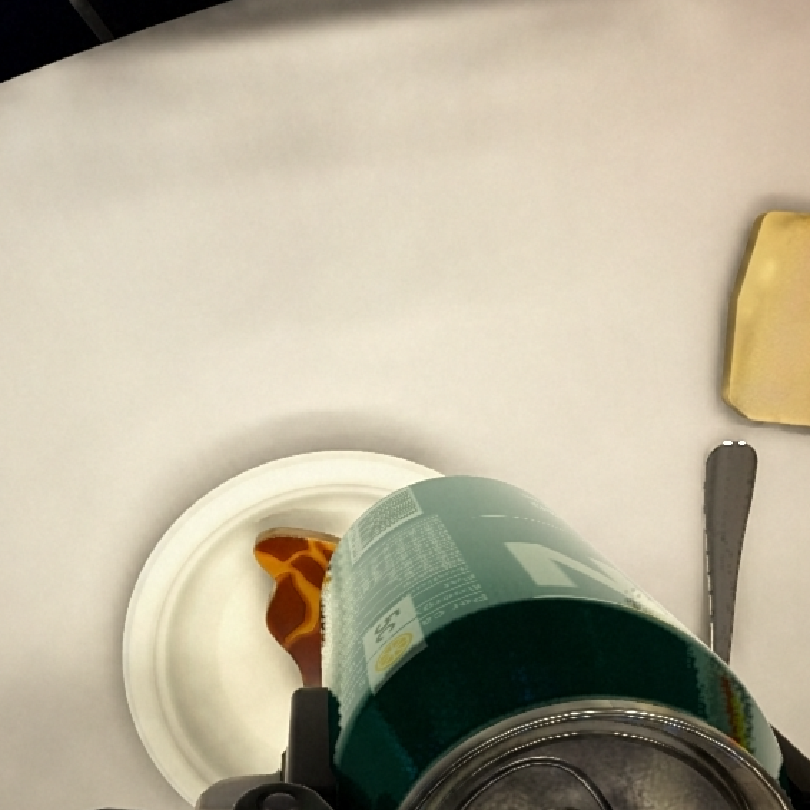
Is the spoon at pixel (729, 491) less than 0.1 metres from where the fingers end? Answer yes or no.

no

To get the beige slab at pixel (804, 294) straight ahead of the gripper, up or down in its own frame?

up

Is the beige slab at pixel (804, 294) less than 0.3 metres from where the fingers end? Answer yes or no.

yes

